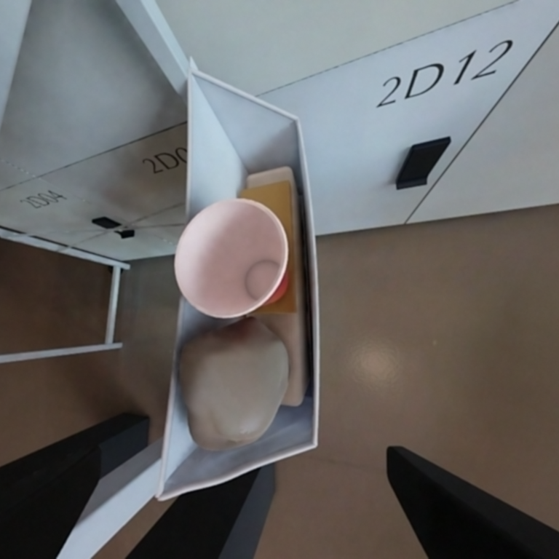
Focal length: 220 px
| point (410, 18) distance (gripper tips) (cm) | 37.2 |
| lateral gap from the gripper to point (254, 337) (cm; use signs: + is right) | 0.7 |
| required lateral move for point (45, 49) | left |
| fingertip plane to the cup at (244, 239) (cm) | 16.2 |
| gripper advance to level with point (254, 337) (cm) | 11.8 |
